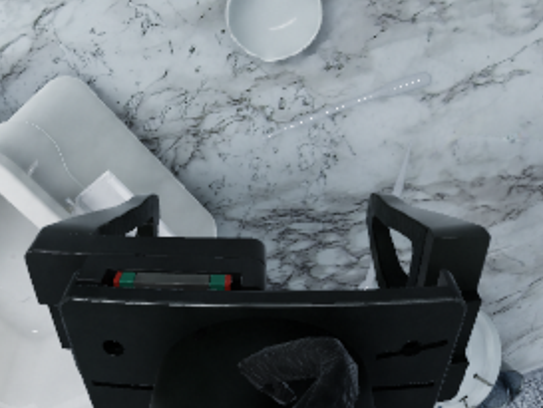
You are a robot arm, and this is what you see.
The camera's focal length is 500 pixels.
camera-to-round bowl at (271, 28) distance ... 338mm
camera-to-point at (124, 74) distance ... 355mm
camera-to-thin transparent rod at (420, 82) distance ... 359mm
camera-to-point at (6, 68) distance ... 344mm
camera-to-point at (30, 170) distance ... 218mm
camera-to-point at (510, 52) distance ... 360mm
